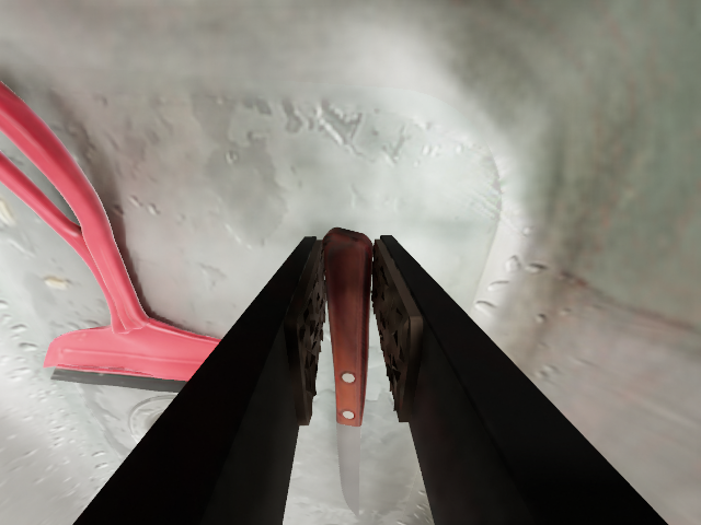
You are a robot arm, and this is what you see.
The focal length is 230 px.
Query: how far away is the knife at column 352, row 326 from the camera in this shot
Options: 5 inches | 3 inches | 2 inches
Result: 3 inches
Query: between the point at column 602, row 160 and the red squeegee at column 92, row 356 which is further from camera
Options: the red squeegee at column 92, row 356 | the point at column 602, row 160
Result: the red squeegee at column 92, row 356
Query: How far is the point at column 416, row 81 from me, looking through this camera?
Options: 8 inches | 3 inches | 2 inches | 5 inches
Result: 3 inches
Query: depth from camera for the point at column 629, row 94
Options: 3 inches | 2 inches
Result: 3 inches
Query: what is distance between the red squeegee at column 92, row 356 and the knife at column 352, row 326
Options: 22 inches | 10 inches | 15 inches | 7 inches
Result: 7 inches
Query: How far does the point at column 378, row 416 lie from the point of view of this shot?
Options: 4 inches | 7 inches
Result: 7 inches
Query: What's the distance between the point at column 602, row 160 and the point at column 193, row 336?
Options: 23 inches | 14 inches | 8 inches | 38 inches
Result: 8 inches
